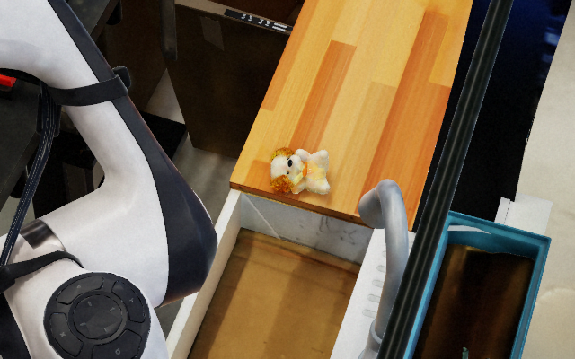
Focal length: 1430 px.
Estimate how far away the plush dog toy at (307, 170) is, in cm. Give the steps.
Physical size ≈ 5.9 cm
Edge pixels: (270, 170), (327, 171)
Size in the image = sqrt((327 - 270)^2 + (171 - 170)^2) = 57 px
Distance = focal length * physical size / size in the image = 1430 * 5.9 / 57 = 148.0 cm
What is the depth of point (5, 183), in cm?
132.4
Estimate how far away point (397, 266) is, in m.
1.221
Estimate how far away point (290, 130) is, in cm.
154.4
